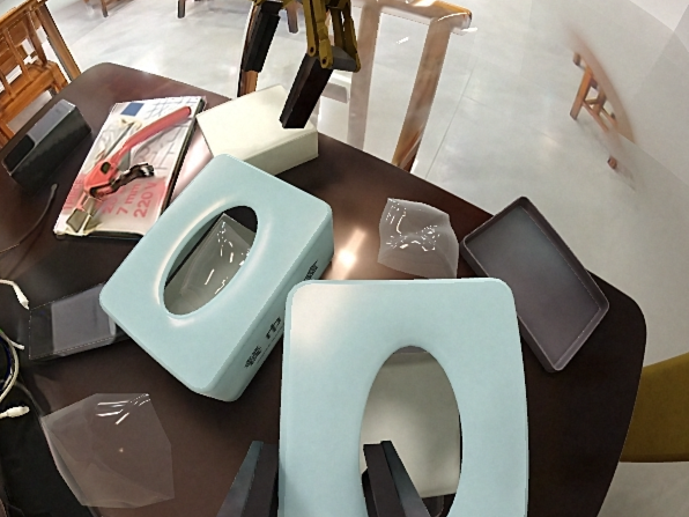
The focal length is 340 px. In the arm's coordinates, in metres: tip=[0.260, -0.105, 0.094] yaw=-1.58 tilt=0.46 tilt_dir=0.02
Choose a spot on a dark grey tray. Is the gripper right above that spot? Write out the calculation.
Dark grey tray: at (512, 245)
Where the gripper would land: (322, 446)
Gap right in the image ≈ 0.188 m
Gap up in the image ≈ 0.159 m
Image right, in the arm's axes = (cos(yaw), sin(yaw)) = (cos(-1.58), sin(-1.58)) = (-0.009, -1.000)
Image up, in the arm's axes = (-sin(yaw), cos(yaw)) = (1.000, -0.009)
Move = gap right · image right + gap up · image up = 0.188 · (-0.009, -1.000) + 0.159 · (1.000, -0.009) = (0.157, -0.189) m
Target = tip + move = (0.260, -0.105) + (0.157, -0.189) = (0.417, -0.294) m
Distance to move = √(0.157² + (-0.189)²) = 0.246 m
Lined up (within 0.02 m)? 0.246 ≥ 0.02, so no
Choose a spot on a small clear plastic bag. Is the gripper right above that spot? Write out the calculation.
Small clear plastic bag: at (133, 442)
Where the gripper would land: (322, 446)
Gap right in the image ≈ -0.147 m
Gap up in the image ≈ -0.020 m
Image right, in the arm's axes = (cos(yaw), sin(yaw)) = (cos(-1.58), sin(-1.58)) = (-0.009, -1.000)
Image up, in the arm's axes = (-sin(yaw), cos(yaw)) = (1.000, -0.009)
Move = gap right · image right + gap up · image up = -0.147 · (-0.009, -1.000) + (-0.020) · (1.000, -0.009) = (-0.019, 0.147) m
Target = tip + move = (0.260, -0.105) + (-0.019, 0.147) = (0.241, 0.042) m
Distance to move = √((-0.019)² + 0.147²) = 0.148 m
Lined up (within 0.02 m)? 0.148 ≥ 0.02, so no
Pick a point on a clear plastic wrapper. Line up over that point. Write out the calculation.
Clear plastic wrapper: at (410, 245)
Where the gripper would land: (322, 446)
Gap right in the image ≈ 0.078 m
Gap up in the image ≈ 0.157 m
Image right, in the arm's axes = (cos(yaw), sin(yaw)) = (cos(-1.58), sin(-1.58)) = (-0.009, -1.000)
Image up, in the arm's axes = (-sin(yaw), cos(yaw)) = (1.000, -0.009)
Move = gap right · image right + gap up · image up = 0.078 · (-0.009, -1.000) + 0.157 · (1.000, -0.009) = (0.156, -0.079) m
Target = tip + move = (0.260, -0.105) + (0.156, -0.079) = (0.416, -0.184) m
Distance to move = √(0.156² + (-0.079)²) = 0.175 m
Already lined up (within 0.02 m)? 0.175 ≥ 0.02, so no
